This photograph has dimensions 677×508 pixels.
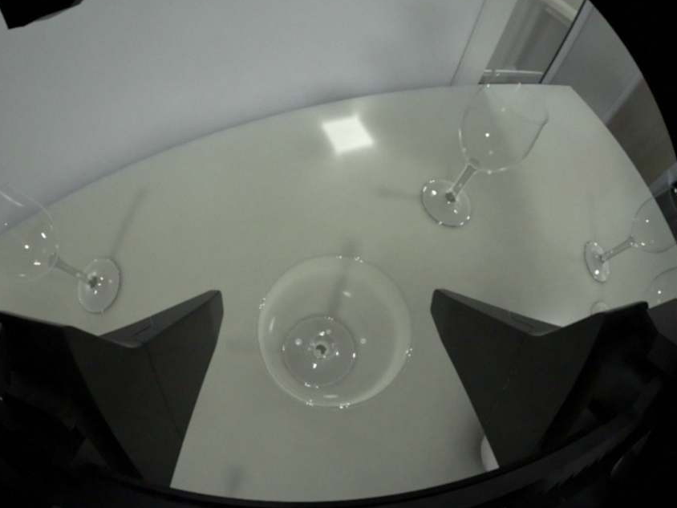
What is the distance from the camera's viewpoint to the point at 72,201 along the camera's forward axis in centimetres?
24.1

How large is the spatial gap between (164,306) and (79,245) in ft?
0.440

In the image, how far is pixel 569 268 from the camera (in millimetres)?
271

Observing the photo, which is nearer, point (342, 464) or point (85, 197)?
point (342, 464)

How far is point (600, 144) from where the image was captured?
1.268ft

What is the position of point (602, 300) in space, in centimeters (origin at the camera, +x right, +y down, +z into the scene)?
(32.6, 5.9, 26.1)

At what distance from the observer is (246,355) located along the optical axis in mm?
211

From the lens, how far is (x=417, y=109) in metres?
0.333

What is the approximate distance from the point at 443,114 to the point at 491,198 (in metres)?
0.130

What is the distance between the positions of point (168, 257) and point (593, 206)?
1.750ft

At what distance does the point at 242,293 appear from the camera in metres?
0.228

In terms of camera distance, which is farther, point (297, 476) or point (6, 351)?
point (297, 476)

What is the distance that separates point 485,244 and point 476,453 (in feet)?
0.637

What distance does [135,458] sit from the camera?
0.044 m

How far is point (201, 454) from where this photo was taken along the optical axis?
17.5 centimetres

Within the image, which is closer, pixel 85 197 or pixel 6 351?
pixel 6 351

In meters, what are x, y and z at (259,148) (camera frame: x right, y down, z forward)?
(-0.081, -0.109, 0.285)
